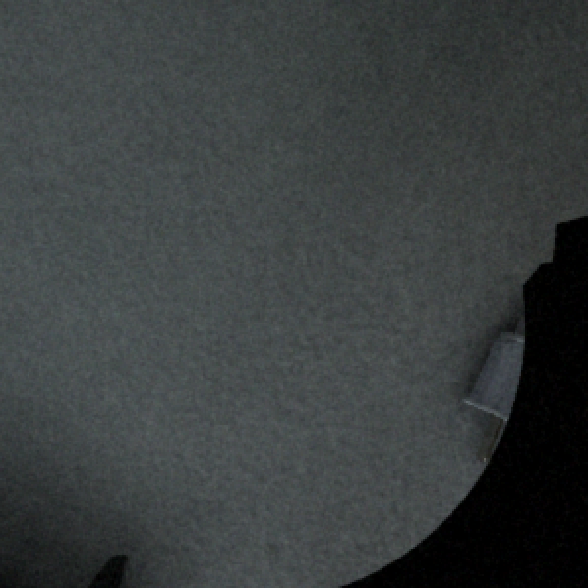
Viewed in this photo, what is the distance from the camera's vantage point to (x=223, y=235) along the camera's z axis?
190 mm

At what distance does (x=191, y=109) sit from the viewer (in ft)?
0.608

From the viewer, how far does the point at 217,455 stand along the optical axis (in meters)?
0.196

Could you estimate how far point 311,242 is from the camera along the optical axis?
19.3 centimetres

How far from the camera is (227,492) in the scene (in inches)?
7.77

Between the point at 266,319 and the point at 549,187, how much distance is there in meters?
0.114

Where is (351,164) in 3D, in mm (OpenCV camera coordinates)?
(20, -47, 192)

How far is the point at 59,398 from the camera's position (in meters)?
0.189

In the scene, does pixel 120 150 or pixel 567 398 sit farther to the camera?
pixel 120 150

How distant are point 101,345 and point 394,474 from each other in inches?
4.64

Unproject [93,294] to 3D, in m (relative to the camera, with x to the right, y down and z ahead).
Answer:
(-0.074, 0.000, 0.187)

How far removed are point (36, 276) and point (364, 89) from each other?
0.137 metres

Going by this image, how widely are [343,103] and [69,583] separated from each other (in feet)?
0.666

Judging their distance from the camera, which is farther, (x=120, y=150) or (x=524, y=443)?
(x=120, y=150)

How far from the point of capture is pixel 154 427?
0.633 ft

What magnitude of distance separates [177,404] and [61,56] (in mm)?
133

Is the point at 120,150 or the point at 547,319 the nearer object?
the point at 547,319

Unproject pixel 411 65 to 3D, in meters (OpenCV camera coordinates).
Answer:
(0.042, -0.083, 0.192)

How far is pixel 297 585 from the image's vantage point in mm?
203

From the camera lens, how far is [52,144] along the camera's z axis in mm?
182

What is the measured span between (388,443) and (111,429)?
102mm
